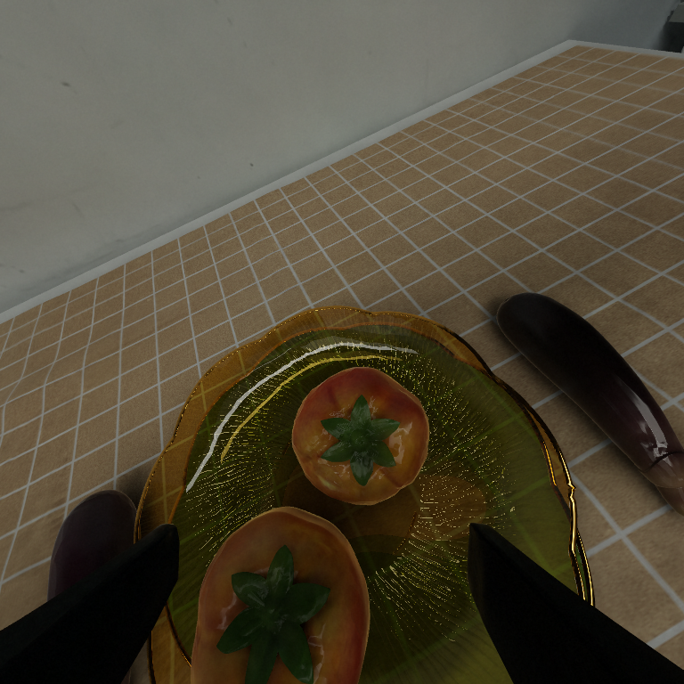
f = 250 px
Estimate the distance from the camera to the dark black eggplant located at x=590, y=365. Answer: 16.1 centimetres
For the surface at x=229, y=207 and the surface at x=480, y=338, whose distance to the camera is larger? Answer: the surface at x=229, y=207
what's the real distance the dark black eggplant located at x=590, y=365 to the surface at x=671, y=457 Answer: 5.9 centimetres
